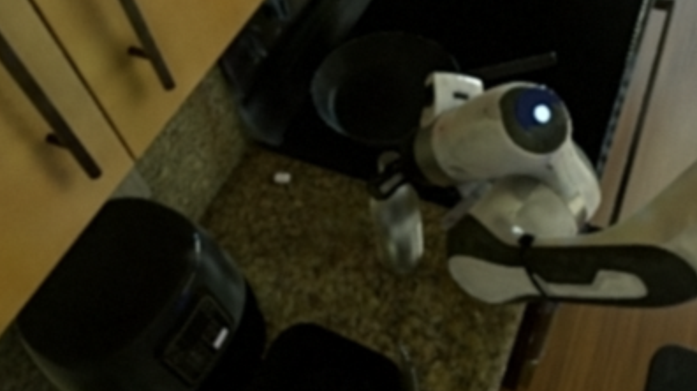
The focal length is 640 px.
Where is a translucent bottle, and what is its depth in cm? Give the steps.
Location: (389, 233)
Edges: (375, 233), (420, 225)
Size in the image = sqrt((420 - 375)^2 + (233 - 225)^2) = 46 px
Actual size: about 7.3 cm
Distance from the camera = focal length * actual size / size in the image = 640 * 7.3 / 46 = 101.6 cm
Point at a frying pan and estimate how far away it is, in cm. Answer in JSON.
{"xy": [372, 81], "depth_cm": 130.5}
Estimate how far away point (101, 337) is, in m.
0.738
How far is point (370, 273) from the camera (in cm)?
110.5
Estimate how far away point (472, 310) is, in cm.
104.6
